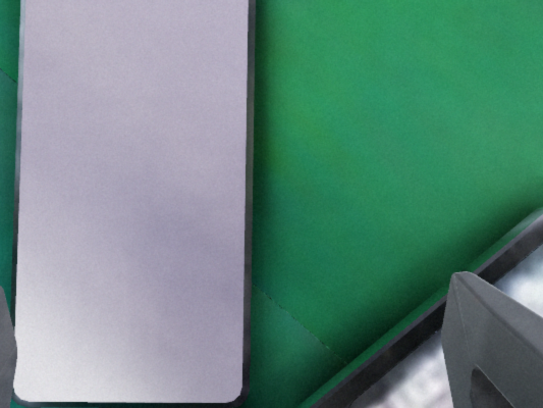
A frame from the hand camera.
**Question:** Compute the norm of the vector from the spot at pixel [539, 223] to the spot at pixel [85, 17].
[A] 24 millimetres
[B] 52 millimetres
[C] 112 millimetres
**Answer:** C

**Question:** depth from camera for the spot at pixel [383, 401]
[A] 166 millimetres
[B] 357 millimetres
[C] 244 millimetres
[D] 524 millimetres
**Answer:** A

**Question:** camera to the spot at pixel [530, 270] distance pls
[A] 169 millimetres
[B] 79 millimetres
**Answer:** A

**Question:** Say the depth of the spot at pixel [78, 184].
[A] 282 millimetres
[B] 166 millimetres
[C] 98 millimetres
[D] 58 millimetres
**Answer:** B

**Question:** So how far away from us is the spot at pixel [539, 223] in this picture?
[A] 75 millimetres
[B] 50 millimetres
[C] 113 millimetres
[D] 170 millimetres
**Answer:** D

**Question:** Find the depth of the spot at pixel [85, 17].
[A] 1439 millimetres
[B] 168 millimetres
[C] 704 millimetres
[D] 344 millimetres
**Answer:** B

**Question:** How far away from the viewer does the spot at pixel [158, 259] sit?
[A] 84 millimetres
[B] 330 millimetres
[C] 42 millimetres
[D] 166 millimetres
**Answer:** D

